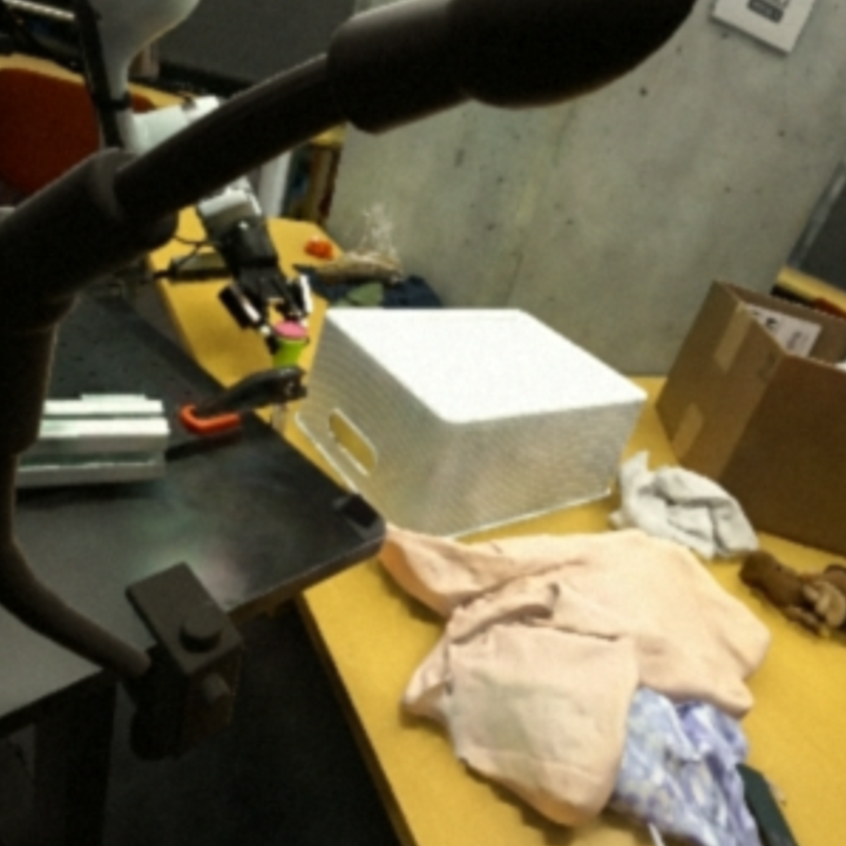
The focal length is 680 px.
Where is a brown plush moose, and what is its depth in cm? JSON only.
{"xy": [790, 586], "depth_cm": 82.1}
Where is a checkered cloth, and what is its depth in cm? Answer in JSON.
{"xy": [702, 750], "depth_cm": 54.6}
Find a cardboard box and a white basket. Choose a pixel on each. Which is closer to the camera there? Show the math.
Cardboard box: pixel (836, 464), depth ≈ 93.8 cm
White basket: pixel (495, 390), depth ≈ 77.9 cm
Depths: 77.9 < 93.8
Closer: white basket
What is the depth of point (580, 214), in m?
1.13
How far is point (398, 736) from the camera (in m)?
0.54
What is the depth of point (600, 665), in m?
0.54
